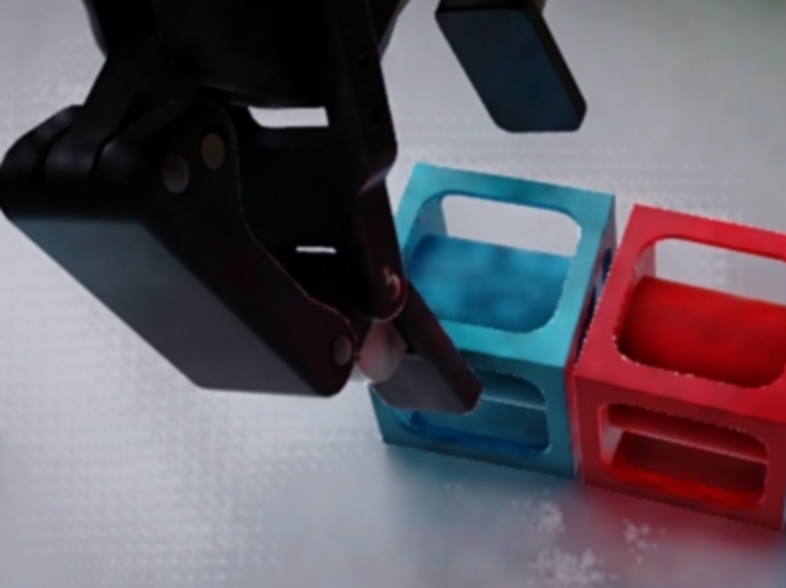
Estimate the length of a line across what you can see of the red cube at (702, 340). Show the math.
Real size ≈ 6.2 cm
Edges: (667, 504), (728, 221)
Size in the image = √((728 - 667)² + (504 - 221)²) = 289 px
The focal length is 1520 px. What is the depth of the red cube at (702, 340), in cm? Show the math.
Distance = focal length × real size / size in the image = 1520 × 6.2 / 289 = 32.6 cm
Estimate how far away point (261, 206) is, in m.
0.258
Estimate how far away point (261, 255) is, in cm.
22.7
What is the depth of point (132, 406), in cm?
35.1
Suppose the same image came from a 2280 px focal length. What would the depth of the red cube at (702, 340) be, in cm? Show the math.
Distance = focal length × real size / size in the image = 2280 × 6.2 / 289 = 48.9 cm
